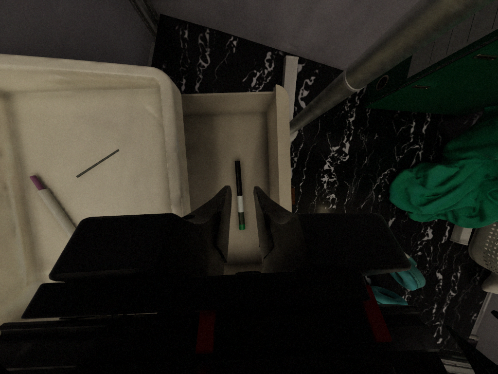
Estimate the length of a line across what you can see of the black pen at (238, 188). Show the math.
Physical span ~ 11.3 cm
Edge pixels: (236, 160), (242, 229)
Span in pixels = sqrt((242 - 236)**2 + (229 - 160)**2) = 69 px
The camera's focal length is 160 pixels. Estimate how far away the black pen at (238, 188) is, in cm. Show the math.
Distance = focal length * physical span / span in pixels = 160 * 11.3 / 69 = 26.2 cm
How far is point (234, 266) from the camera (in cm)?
27.4
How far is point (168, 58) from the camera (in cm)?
38.5
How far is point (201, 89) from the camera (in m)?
0.40
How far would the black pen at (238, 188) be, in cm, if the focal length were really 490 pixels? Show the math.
Distance = focal length * physical span / span in pixels = 490 * 11.3 / 69 = 80.2 cm
